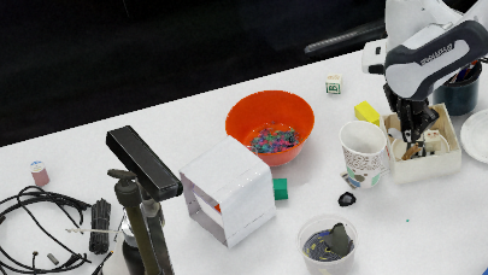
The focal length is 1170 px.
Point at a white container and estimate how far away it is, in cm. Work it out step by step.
Pixel: (239, 192)
Opposite edges: (202, 154), (255, 229)
Apparent size = sqrt((255 - 202)^2 + (229 - 154)^2) = 92 px
Real size ≈ 17.4 cm
Depth = focal length * real size / apparent size = 1170 * 17.4 / 92 = 221.3 cm
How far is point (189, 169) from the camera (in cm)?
213.6
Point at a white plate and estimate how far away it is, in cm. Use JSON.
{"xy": [481, 122], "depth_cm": 235.2}
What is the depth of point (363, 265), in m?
2.16
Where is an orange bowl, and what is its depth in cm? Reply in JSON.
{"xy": [287, 107], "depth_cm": 235.9}
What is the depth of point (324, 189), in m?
2.27
